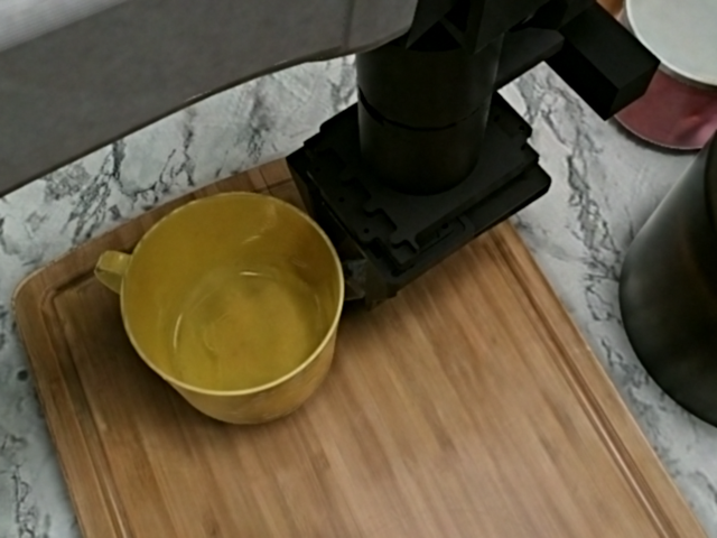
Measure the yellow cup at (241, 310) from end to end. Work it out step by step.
True size ≈ 12.2 cm
Endpoints: (179, 206), (299, 406)
Apparent size = √((299 − 179)² + (406 − 206)²) = 233 px
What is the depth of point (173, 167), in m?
0.531
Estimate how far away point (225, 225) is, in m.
0.427
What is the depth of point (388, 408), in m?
0.444
